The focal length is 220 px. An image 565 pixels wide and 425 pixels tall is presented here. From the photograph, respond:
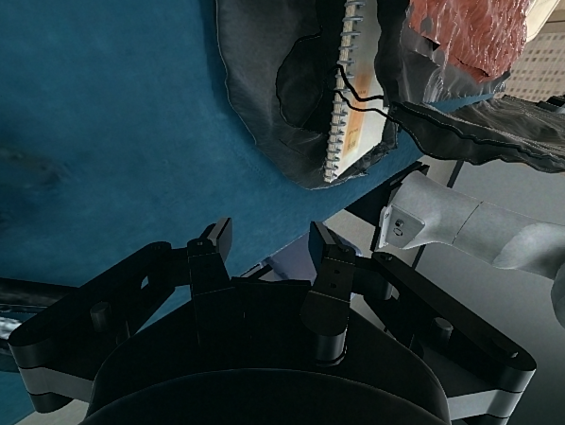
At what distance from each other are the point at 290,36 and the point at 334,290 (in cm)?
17.6

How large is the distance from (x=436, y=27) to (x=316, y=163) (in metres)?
0.14

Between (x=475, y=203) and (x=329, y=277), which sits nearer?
(x=329, y=277)

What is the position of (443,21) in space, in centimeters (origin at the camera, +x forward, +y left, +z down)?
(16.0, -10.9, -13.1)

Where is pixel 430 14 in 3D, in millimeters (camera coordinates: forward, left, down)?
(143, -89, -122)

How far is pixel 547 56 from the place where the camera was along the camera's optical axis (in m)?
0.85

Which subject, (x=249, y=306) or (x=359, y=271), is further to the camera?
(x=359, y=271)

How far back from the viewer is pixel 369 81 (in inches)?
9.74

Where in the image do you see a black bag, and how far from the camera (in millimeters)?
[262, 18], 154 millimeters

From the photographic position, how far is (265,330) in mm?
64

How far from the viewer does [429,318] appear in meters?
0.08

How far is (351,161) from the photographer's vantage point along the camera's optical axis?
29.2 cm

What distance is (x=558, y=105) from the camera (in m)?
0.26

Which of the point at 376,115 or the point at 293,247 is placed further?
the point at 293,247

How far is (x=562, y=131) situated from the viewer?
8.52 inches

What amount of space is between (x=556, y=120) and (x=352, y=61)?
0.21m

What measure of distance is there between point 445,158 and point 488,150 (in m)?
0.02

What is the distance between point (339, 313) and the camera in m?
0.06
